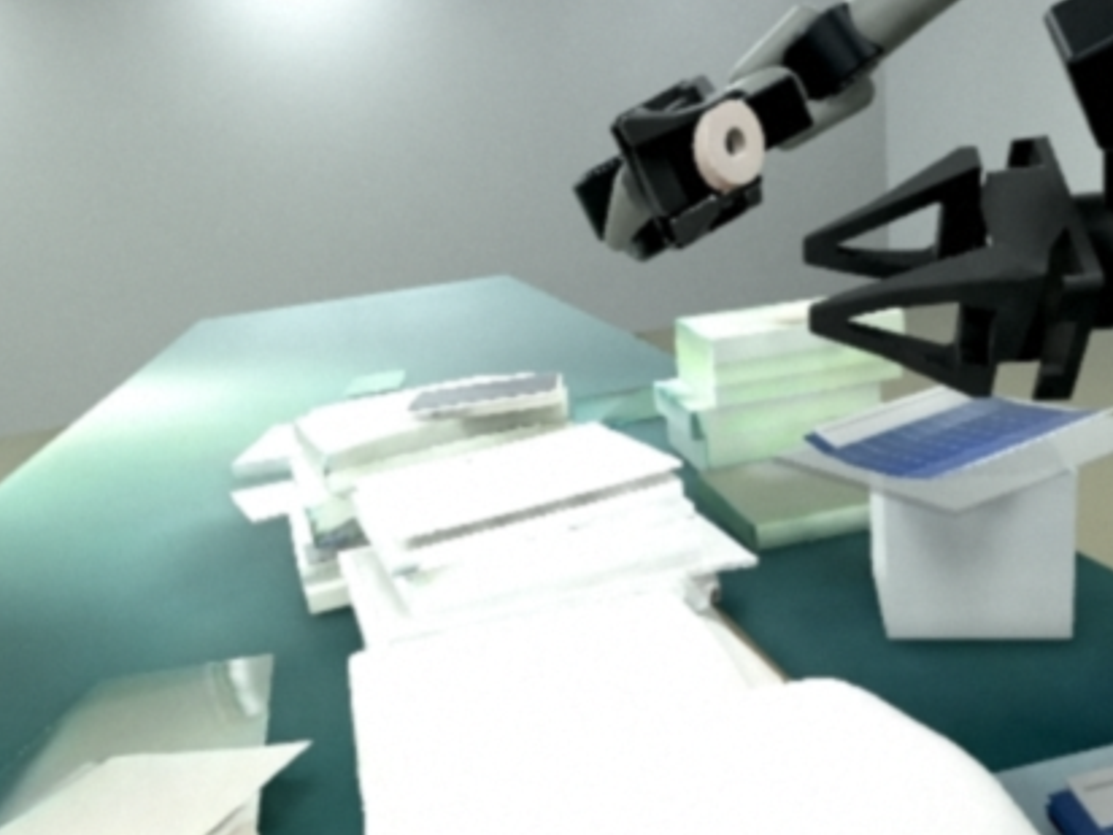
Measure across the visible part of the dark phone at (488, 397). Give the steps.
Physical size ~ 15.3 cm
Edges: (405, 409), (561, 387)
Size in the image = sqrt((561 - 405)**2 + (409 - 387)**2) = 158 px
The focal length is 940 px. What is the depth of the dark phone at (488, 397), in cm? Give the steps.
Distance = focal length * physical size / size in the image = 940 * 15.3 / 158 = 91.0 cm
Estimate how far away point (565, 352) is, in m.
1.994
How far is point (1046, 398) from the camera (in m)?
0.381
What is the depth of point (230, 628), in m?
0.880
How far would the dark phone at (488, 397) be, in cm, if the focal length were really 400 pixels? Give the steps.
Distance = focal length * physical size / size in the image = 400 * 15.3 / 158 = 38.7 cm
